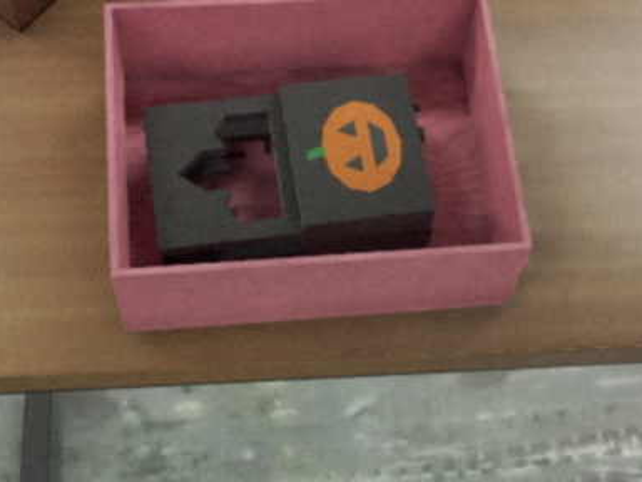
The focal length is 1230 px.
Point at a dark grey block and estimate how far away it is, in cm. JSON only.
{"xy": [323, 148], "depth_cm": 48.9}
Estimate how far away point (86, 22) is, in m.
0.554
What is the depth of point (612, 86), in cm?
56.7
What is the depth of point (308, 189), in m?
0.480
